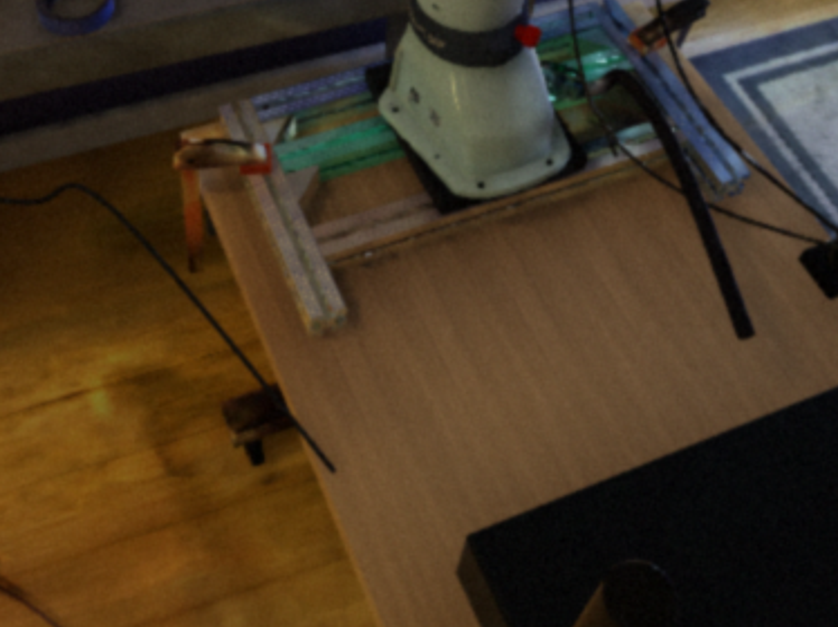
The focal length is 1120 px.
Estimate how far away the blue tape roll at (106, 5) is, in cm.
139.6
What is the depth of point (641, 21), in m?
1.39
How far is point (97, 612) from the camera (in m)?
1.71
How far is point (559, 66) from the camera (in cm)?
122.3
